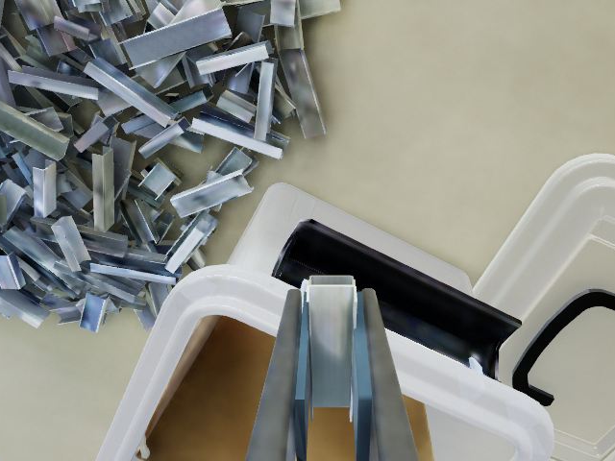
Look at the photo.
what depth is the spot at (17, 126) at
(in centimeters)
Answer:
28.7 centimeters.
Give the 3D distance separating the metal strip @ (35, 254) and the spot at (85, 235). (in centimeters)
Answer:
3.3 centimeters.
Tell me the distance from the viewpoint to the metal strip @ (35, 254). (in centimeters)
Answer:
32.6 centimeters.
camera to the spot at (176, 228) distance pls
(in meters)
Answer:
0.337 meters.
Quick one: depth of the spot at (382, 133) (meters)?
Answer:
0.288 meters.
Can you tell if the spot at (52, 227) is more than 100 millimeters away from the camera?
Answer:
Yes.
